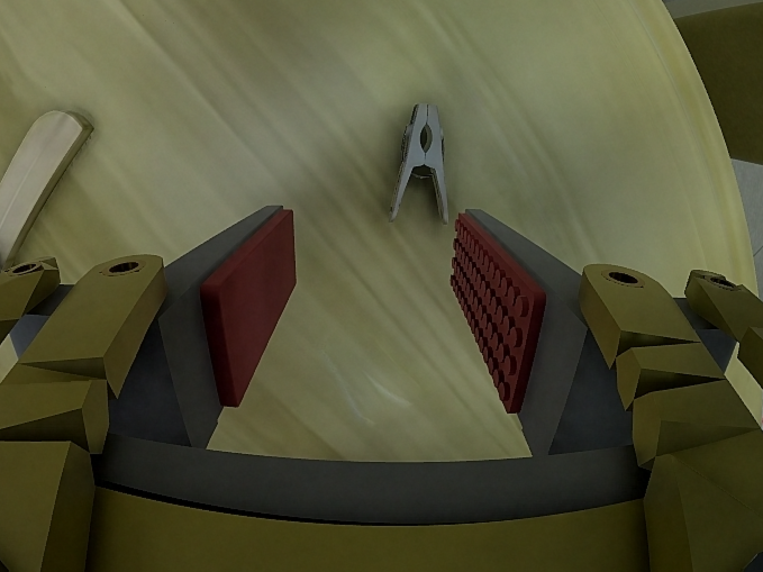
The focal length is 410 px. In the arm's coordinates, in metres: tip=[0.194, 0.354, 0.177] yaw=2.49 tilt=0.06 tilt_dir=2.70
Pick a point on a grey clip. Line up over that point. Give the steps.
Grey clip: pixel (411, 130)
Going straight down, the gripper lands at: (363, 200)
Error right in the picture ≈ 0.020 m
Error up in the picture ≈ 0.033 m
Picture right, in the arm's axes = (cos(yaw), sin(yaw)) = (cos(2.49), sin(2.49)) = (-0.795, 0.606)
Picture up, in the arm's axes = (-sin(yaw), cos(yaw)) = (-0.606, -0.795)
Move = error right · picture right + error up · picture up = 0.020 · (-0.795, 0.606) + 0.033 · (-0.606, -0.795) = (-0.036, -0.014) m
New position = tip + move = (0.194, 0.354) + (-0.036, -0.014) = (0.158, 0.340) m
Distance to move = √((-0.036)² + (-0.014)²) = 0.039 m
Already lined up (within 0.02 m)? 0.039 ≥ 0.02, so no
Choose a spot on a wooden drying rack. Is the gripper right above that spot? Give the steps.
Wooden drying rack: pixel (56, 146)
Going straight down, the gripper lands at: (363, 200)
Error right in the picture ≈ -0.156 m
Error up in the picture ≈ 0.038 m
Picture right, in the arm's axes = (cos(yaw), sin(yaw)) = (cos(2.49), sin(2.49)) = (-0.795, 0.606)
Picture up, in the arm's axes = (-sin(yaw), cos(yaw)) = (-0.606, -0.795)
Move = error right · picture right + error up · picture up = -0.156 · (-0.795, 0.606) + 0.038 · (-0.606, -0.795) = (0.101, -0.125) m
New position = tip + move = (0.194, 0.354) + (0.101, -0.125) = (0.295, 0.229) m
Distance to move = √(0.101² + (-0.125)²) = 0.161 m
Lined up (within 0.02 m)? 0.161 ≥ 0.02, so no
